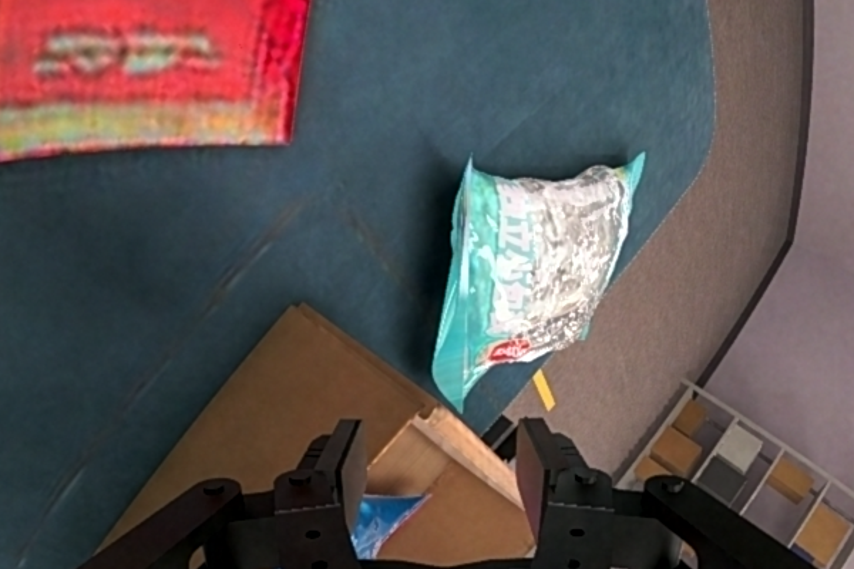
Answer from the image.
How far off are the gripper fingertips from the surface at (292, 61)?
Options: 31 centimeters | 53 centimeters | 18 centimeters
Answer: 18 centimeters
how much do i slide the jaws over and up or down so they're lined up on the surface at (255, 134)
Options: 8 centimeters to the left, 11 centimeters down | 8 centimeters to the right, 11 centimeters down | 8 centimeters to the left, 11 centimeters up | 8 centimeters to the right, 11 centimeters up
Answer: 8 centimeters to the left, 11 centimeters up
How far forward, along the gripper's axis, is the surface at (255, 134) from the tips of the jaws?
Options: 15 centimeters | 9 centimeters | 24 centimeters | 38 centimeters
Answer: 9 centimeters
